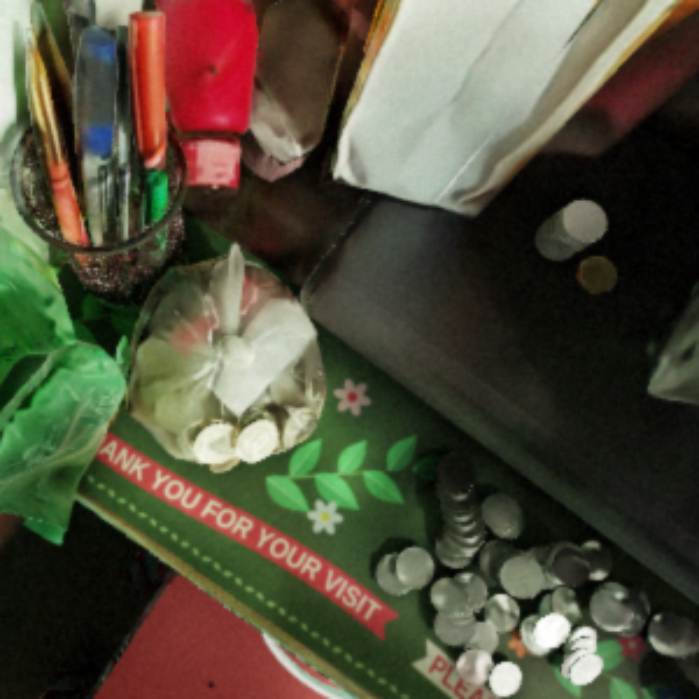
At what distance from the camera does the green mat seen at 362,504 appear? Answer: around 27.9 centimeters
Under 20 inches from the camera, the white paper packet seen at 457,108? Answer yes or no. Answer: yes
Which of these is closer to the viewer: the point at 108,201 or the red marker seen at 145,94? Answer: the red marker seen at 145,94
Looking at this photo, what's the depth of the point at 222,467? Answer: around 24.5 centimeters
